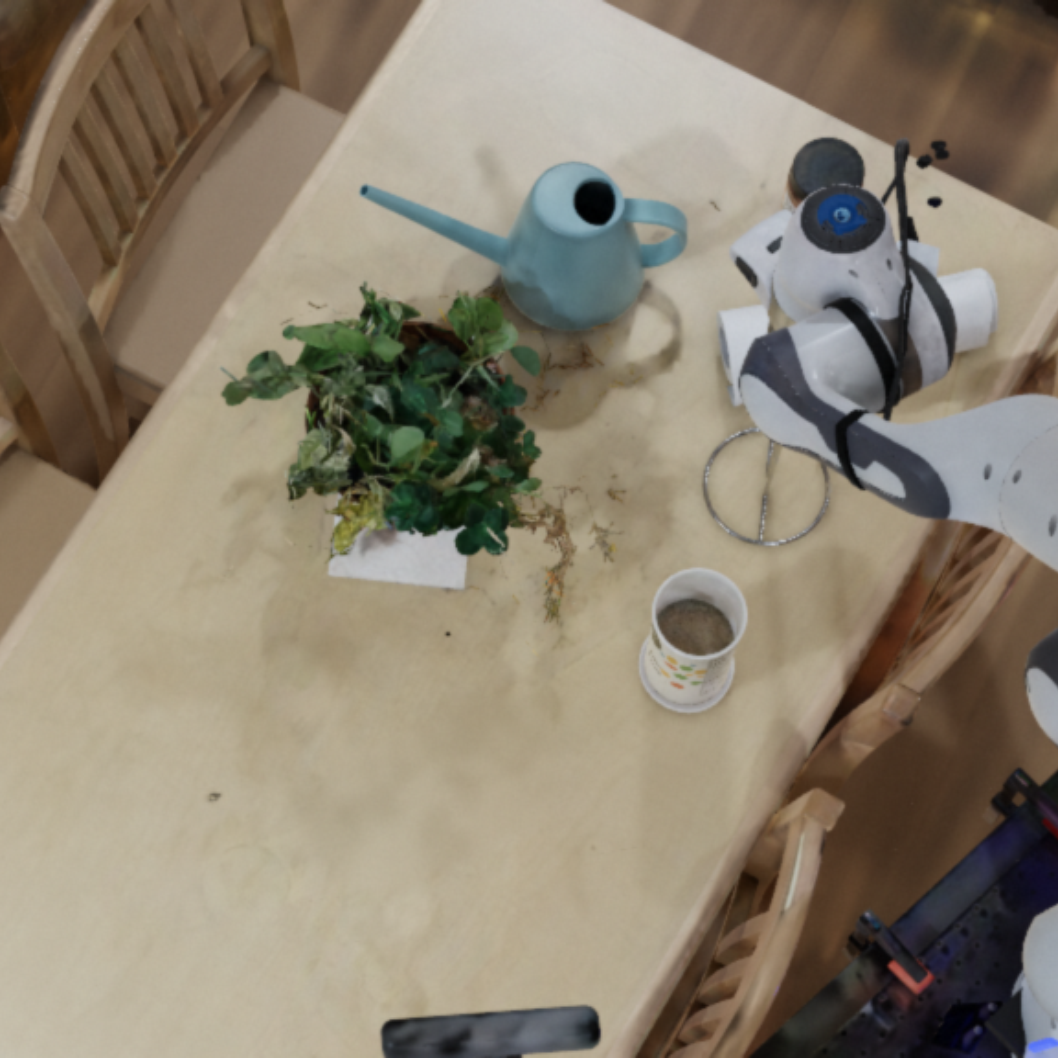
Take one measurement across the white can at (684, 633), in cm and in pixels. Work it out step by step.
Physical span ~ 8.4 cm
Edge pixels: (652, 623), (734, 650)
Span in pixels = sqrt((734 - 652)**2 + (650 - 623)**2) = 86 px
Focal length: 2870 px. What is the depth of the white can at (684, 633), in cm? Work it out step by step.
Depth = focal length * physical span / span in pixels = 2870 * 8.4 / 86 = 280.3 cm
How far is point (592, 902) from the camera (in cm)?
278.3
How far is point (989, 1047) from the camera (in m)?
2.667
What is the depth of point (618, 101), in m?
3.057
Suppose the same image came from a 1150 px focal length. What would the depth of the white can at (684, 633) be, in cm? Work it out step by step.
Depth = focal length * physical span / span in pixels = 1150 * 8.4 / 86 = 112.3 cm
